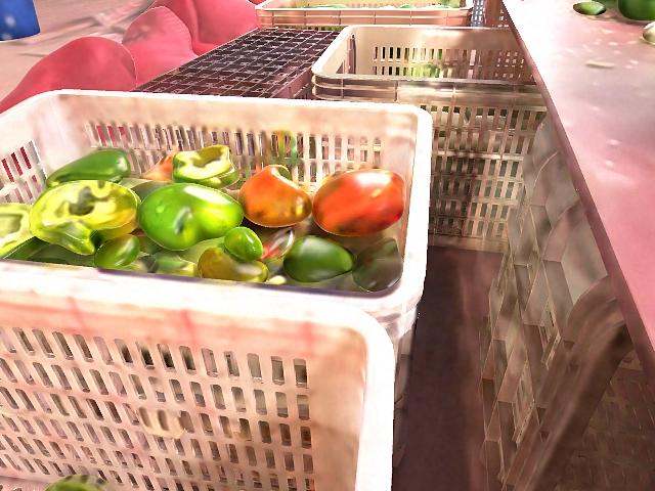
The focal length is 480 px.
**Is the white crate @ x=58, y=119 located more distant from the camera compared to the point at x=417, y=213?**
Yep.

**What depth would a depth sensor at the camera report for the point at x=96, y=443?**
16.9 inches.

**Where along the depth axis is the point at x=104, y=277, counting from the camera?**
13.1 inches.

**Depth to the point at x=362, y=354, please.**
11.2 inches.

